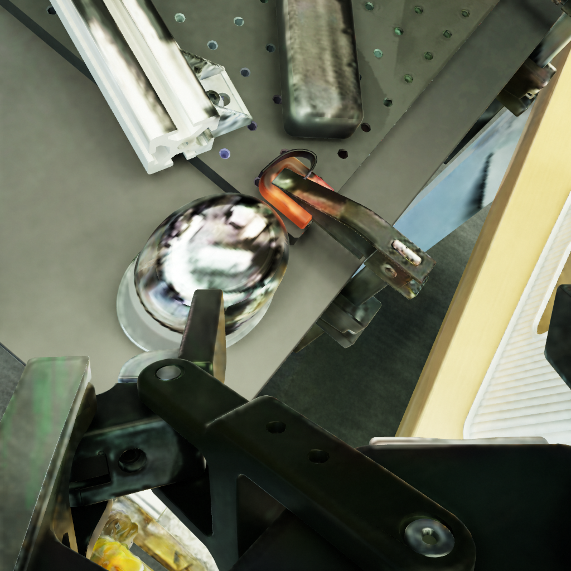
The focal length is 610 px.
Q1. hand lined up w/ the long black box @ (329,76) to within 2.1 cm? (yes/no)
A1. no

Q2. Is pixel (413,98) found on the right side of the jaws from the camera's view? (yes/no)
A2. yes

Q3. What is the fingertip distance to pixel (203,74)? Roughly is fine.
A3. about 23 cm

